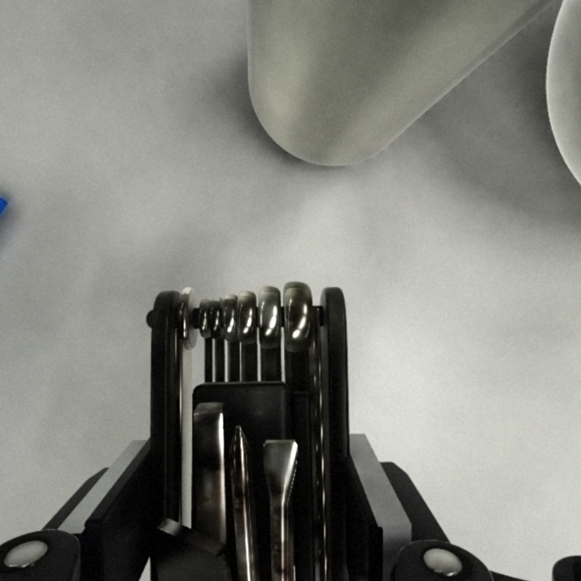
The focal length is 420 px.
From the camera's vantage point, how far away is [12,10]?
0.176 metres

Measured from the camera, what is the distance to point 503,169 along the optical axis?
0.194 meters

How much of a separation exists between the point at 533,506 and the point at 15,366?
25.1 centimetres

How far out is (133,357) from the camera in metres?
0.189

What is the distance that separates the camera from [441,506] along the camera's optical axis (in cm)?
20.4

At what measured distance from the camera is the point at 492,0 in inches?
2.54

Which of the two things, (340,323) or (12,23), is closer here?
(340,323)

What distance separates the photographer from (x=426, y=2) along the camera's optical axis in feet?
0.213

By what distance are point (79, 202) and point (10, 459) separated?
0.121m

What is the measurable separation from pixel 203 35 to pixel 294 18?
118mm

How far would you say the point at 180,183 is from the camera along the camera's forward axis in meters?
0.185

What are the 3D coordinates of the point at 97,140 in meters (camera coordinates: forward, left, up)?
(0.182, 0.084, 0.065)

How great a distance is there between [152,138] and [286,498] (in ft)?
0.524

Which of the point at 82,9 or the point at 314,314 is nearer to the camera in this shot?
the point at 314,314

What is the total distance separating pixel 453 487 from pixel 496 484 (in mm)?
21

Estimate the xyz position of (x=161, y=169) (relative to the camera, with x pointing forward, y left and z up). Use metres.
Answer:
(0.184, 0.057, 0.053)

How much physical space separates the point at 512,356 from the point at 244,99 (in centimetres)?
16.9

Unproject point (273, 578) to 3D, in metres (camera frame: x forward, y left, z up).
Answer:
(0.084, 0.003, -0.057)

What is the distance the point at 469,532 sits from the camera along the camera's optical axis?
0.674 ft

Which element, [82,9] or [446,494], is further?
[446,494]

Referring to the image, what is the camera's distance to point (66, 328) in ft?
0.612
